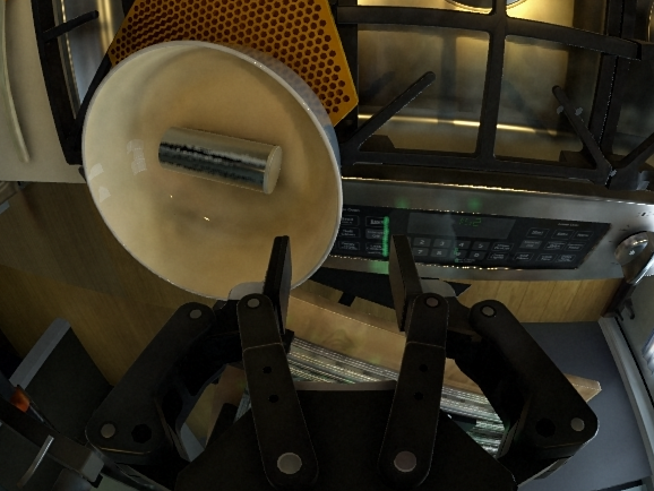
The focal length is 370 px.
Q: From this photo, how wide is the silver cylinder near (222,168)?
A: That'd be about 31 millimeters.
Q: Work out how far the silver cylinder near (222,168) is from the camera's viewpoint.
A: Approximately 234 millimeters.
